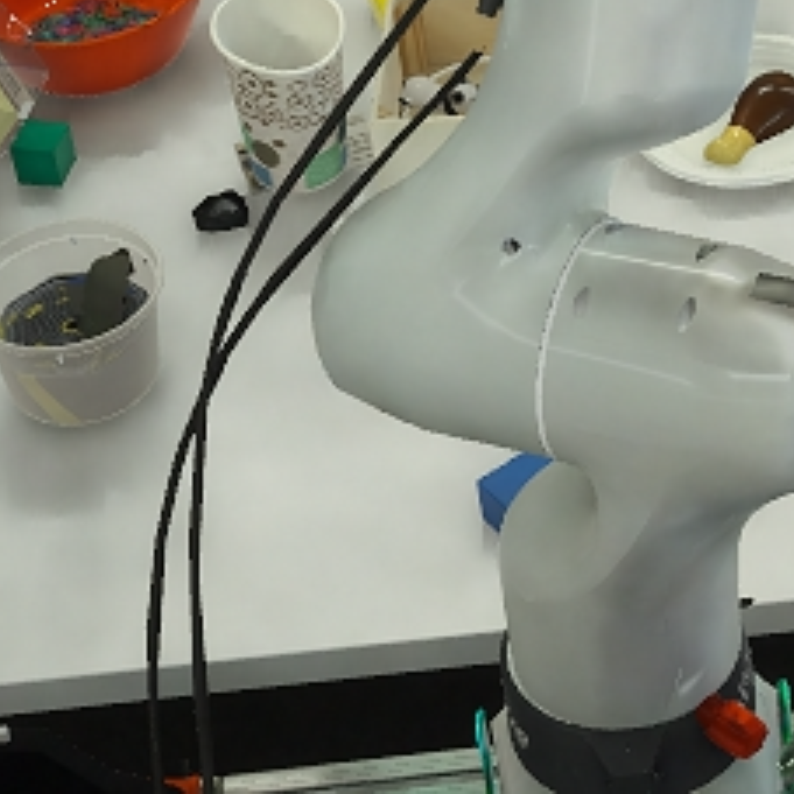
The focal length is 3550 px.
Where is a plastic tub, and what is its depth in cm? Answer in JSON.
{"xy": [117, 358], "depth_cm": 204.4}
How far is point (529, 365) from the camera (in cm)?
152.3
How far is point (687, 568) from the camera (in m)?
1.586
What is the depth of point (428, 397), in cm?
154.7
